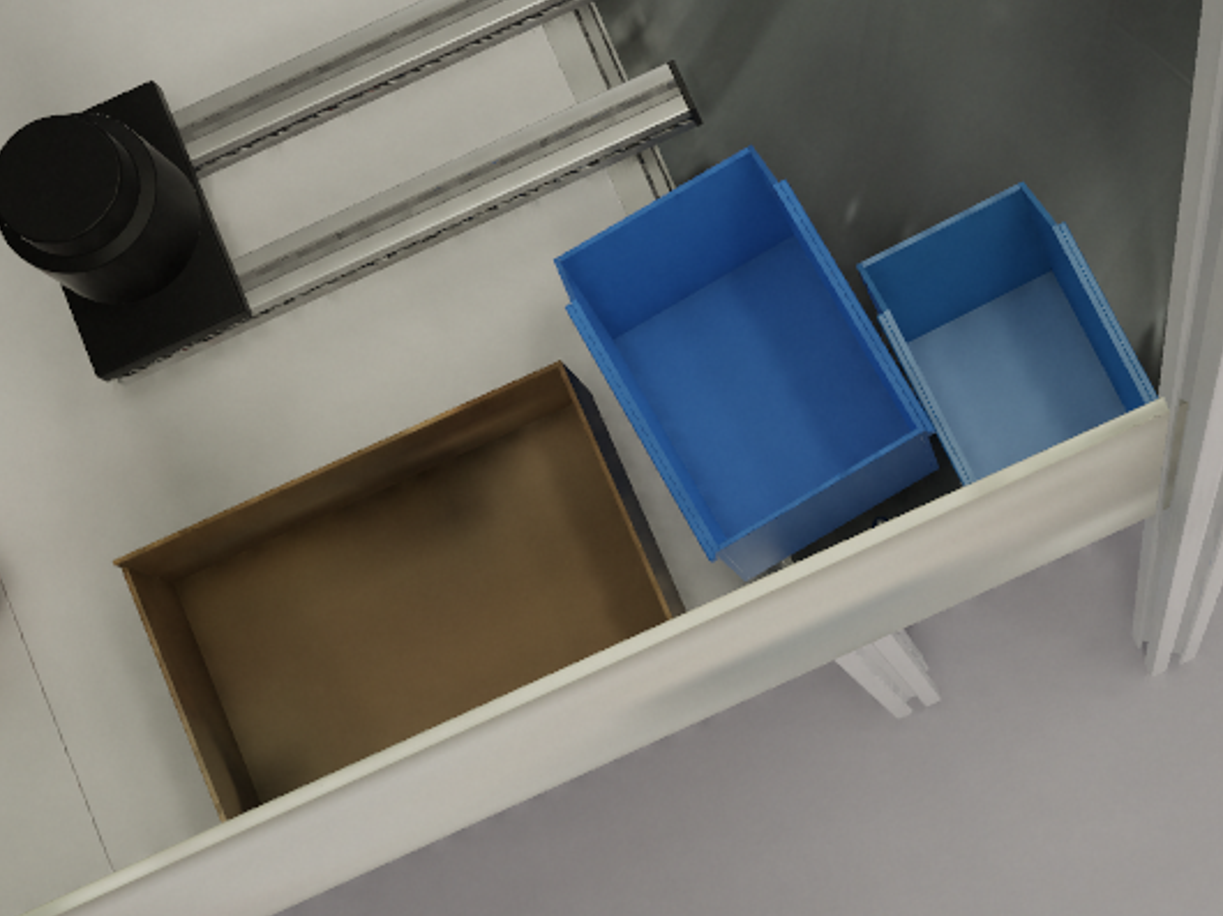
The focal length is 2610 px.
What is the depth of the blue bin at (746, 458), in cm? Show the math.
Physical size ~ 19.3 cm
Opposite edges: (651, 203), (839, 525)
Size in pixels = sqrt((839 - 651)**2 + (525 - 203)**2) = 373 px
Distance = focal length * physical size / size in pixels = 2610 * 19.3 / 373 = 135.0 cm
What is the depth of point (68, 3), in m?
1.444
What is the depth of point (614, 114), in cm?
139.3
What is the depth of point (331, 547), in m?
1.379
